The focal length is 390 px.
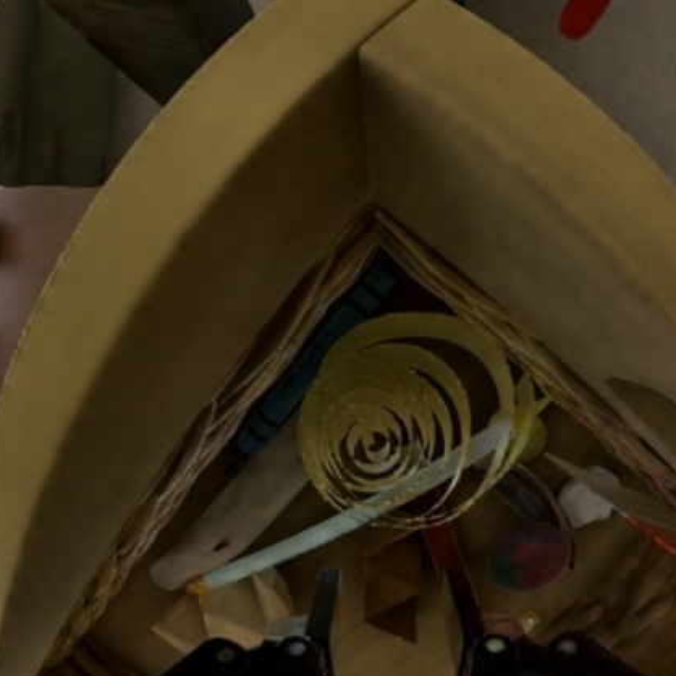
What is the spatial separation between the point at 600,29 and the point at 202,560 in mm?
1164

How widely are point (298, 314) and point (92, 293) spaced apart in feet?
0.191

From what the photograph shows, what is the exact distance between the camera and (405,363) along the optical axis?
0.125 metres

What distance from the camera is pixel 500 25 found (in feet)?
2.044

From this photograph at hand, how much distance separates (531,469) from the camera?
0.432 feet

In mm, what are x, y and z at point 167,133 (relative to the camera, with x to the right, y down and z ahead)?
(-14, -16, 26)

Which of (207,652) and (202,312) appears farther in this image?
(207,652)

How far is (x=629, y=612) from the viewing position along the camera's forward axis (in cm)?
9.9

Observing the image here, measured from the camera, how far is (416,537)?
0.134 m

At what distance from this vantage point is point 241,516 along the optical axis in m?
0.130

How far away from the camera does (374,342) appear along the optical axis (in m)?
0.133

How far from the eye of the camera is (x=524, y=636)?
80 millimetres

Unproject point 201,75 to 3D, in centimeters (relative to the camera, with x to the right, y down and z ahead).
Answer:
(-1.2, -2.1, 2.6)

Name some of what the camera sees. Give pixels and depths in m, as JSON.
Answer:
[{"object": "yellow tape measure", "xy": [350, 388], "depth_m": 0.116}, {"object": "driftwood stick", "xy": [261, 505], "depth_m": 0.130}, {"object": "quiz card", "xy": [657, 537], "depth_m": 0.055}]

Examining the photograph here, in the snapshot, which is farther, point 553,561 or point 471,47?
point 553,561

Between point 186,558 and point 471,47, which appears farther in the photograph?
point 186,558

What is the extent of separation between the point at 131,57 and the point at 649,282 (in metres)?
0.272
